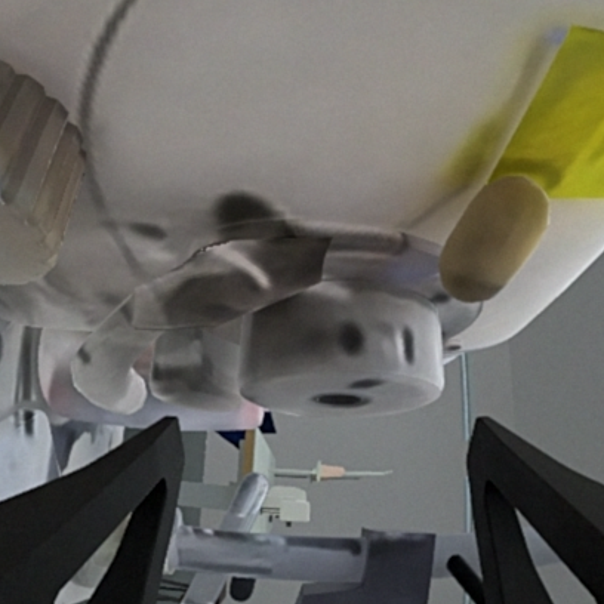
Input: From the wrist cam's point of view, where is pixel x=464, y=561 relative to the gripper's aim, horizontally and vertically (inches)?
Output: 3.6 inches to the right / 8.1 inches down.
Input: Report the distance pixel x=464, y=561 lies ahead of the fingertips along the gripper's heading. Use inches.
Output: 4.0 inches.
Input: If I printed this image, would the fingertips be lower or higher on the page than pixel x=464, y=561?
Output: Higher.
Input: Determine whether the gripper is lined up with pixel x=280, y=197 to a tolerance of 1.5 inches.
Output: No.
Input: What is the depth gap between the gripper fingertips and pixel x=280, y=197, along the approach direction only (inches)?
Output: 0.3 inches.
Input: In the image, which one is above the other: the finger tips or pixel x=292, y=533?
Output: The finger tips.
